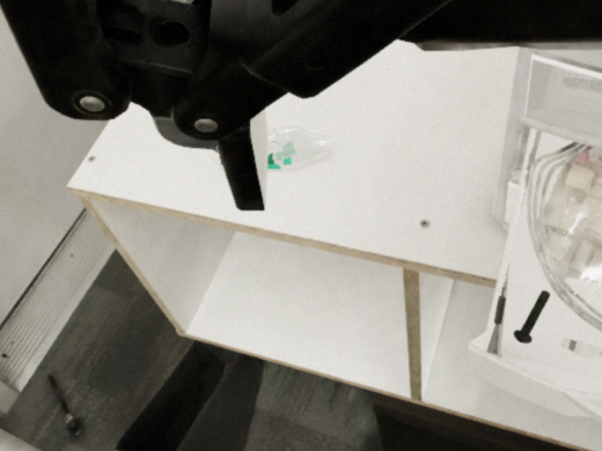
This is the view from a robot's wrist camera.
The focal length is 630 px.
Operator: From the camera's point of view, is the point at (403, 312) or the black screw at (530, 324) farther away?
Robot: the point at (403, 312)
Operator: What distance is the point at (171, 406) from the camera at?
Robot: roughly 108.7 cm
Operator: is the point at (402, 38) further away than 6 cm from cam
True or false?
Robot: true
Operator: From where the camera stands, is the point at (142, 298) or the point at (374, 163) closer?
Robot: the point at (374, 163)
